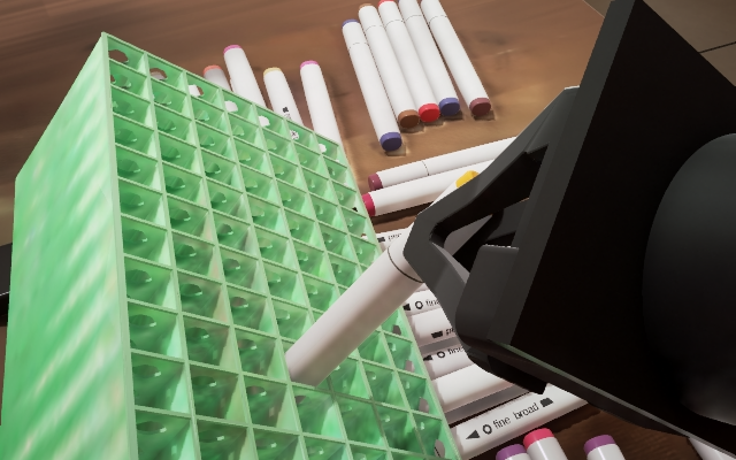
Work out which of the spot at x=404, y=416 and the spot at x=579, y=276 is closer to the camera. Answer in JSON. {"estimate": "spot at x=579, y=276"}
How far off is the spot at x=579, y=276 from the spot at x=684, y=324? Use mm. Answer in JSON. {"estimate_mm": 21}
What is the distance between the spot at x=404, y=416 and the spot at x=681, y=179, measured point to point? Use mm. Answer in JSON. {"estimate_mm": 177}
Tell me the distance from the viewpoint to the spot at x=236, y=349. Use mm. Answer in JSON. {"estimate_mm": 252}
